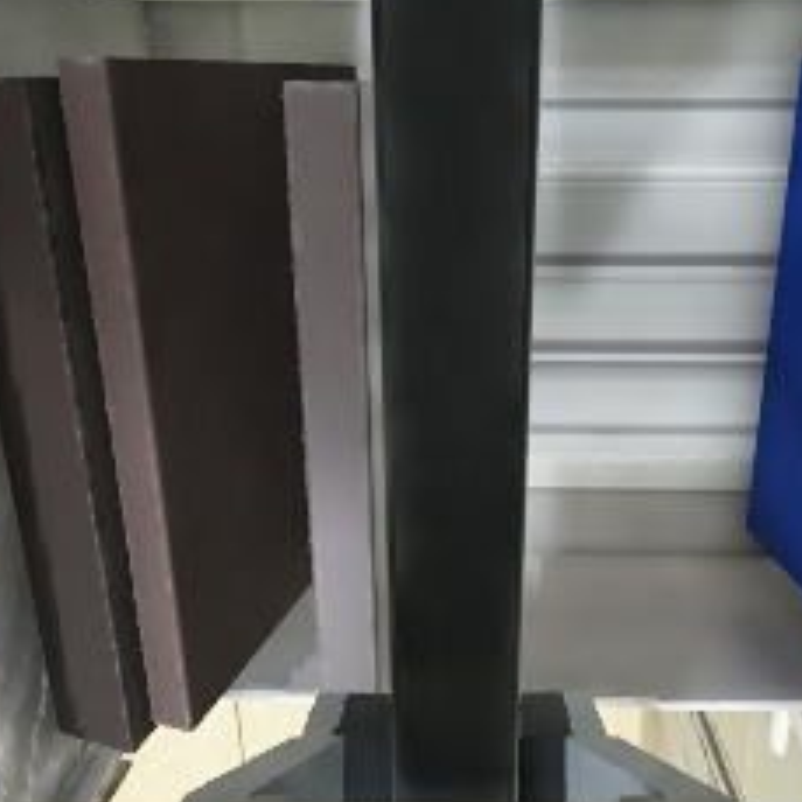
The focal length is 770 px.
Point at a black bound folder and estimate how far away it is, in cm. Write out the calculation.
Location: (478, 159)
Edges: (381, 351), (532, 351)
Size in pixels = 532 - 381 = 151 px
Real size ≈ 1.5 cm
Depth = focal length * real size / size in pixels = 770 * 1.5 / 151 = 7.6 cm
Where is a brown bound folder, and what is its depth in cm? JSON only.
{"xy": [68, 527], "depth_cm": 32.9}
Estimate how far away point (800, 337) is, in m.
0.478
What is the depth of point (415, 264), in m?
0.076
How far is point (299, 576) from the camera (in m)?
0.452
